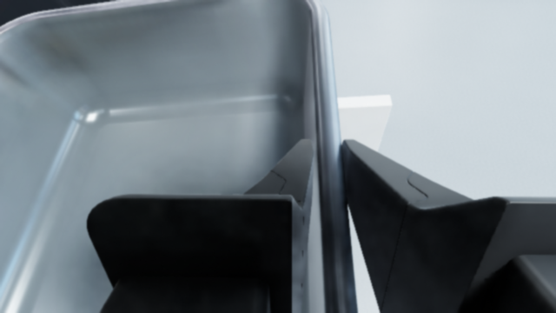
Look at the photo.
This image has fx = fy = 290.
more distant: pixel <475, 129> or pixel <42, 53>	pixel <475, 129>
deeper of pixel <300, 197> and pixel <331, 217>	pixel <331, 217>
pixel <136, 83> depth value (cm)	22.2
